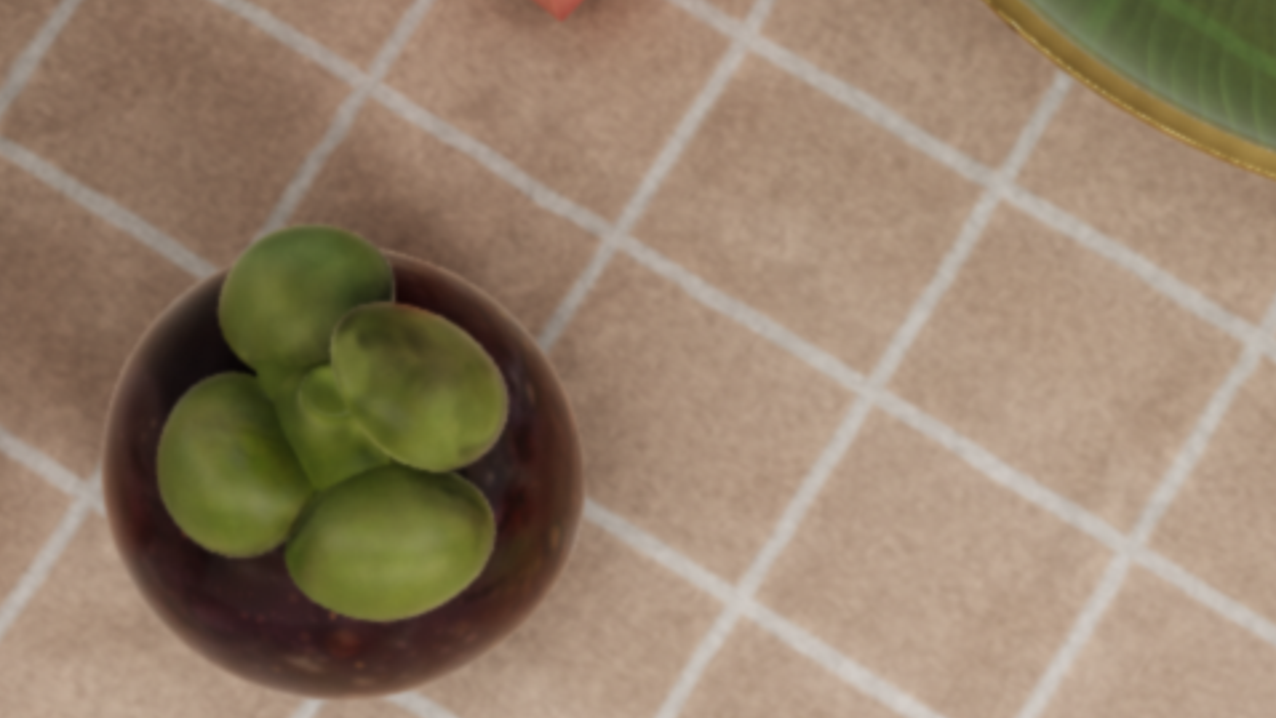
viewer distance to the mangosteen at (241, 479): 7 in
